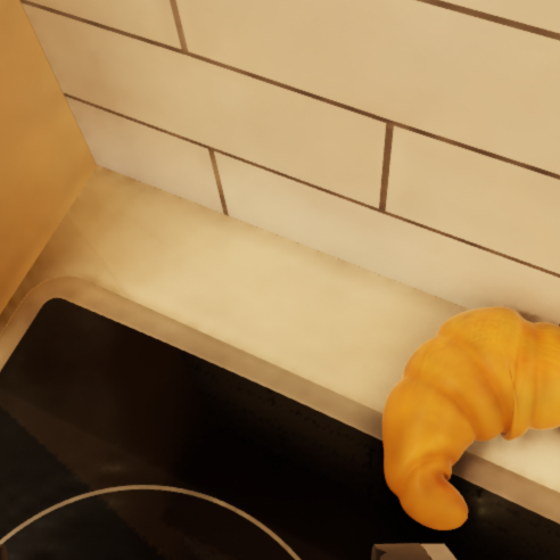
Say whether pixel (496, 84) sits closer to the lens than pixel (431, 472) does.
Yes
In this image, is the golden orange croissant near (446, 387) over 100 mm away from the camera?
Yes
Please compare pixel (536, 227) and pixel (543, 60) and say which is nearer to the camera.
Pixel (543, 60)
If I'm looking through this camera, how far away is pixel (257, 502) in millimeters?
Roughly 225 mm
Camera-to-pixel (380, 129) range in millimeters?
Roughly 193 mm
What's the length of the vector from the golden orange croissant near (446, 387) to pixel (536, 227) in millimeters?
Roughly 44 mm
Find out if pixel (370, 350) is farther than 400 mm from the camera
No
